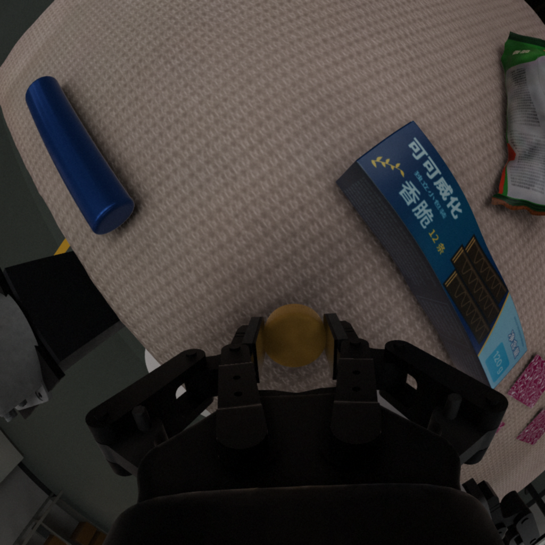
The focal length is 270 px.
| point column 247, row 341 vs point column 281, row 348 nearer | point column 247, row 341 |
| the playing card at pixel column 534, row 379 vs the blue cookie box at pixel column 423, row 245 nearer | blue cookie box |
| point column 385, row 205 vs point column 445, row 343 nearer | point column 385, row 205 |
